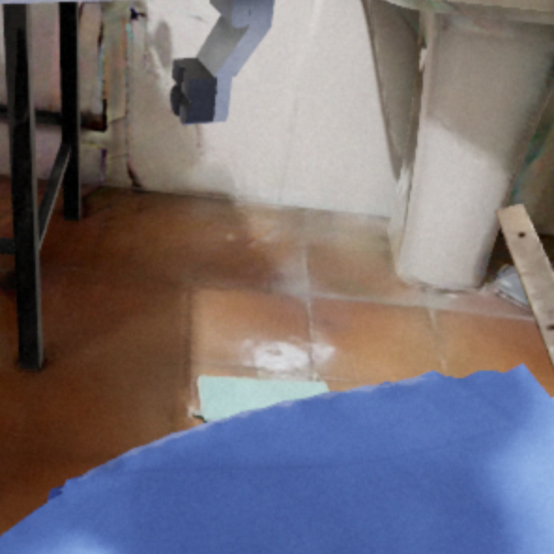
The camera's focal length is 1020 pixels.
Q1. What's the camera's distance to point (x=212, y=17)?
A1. 5.6ft

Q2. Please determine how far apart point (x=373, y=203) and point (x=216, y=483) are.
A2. 4.7ft

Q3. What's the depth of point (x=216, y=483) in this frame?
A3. 1.8ft

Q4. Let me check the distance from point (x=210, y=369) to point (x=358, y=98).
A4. 1.9ft

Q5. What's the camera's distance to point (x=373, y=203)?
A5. 6.3ft

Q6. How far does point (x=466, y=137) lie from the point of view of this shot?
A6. 5.3ft

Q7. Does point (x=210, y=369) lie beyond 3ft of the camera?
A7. yes

